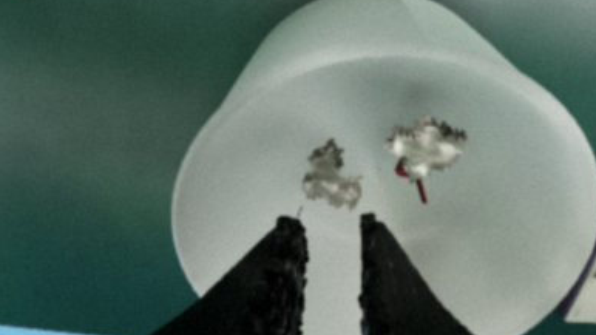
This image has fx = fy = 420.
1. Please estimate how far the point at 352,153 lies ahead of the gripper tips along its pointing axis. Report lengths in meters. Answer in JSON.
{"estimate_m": 0.026}
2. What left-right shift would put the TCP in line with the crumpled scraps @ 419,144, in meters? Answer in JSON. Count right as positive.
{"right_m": 0.020}
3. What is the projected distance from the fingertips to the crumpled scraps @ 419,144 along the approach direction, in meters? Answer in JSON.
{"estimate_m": 0.020}
